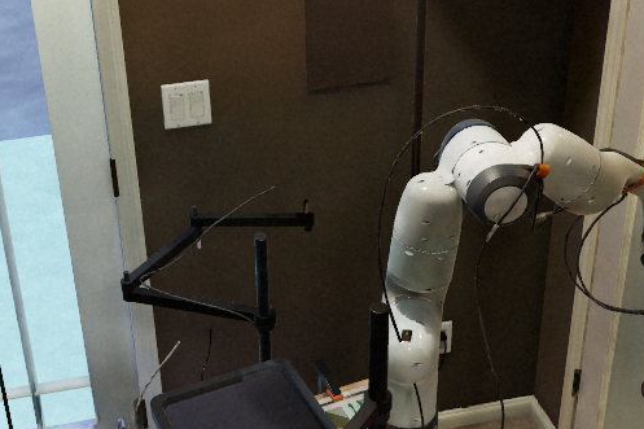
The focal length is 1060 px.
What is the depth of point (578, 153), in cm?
168.4
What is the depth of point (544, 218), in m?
1.794
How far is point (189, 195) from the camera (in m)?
2.624
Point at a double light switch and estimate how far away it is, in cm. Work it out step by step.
Position in the image: (166, 90)
Edges: (163, 107), (209, 101)
Apparent span = sqrt((209 - 163)^2 + (107 - 101)^2) = 46 px
True span: about 11.1 cm
Depth = focal length * true span / apparent span = 1060 * 11.1 / 46 = 255.8 cm
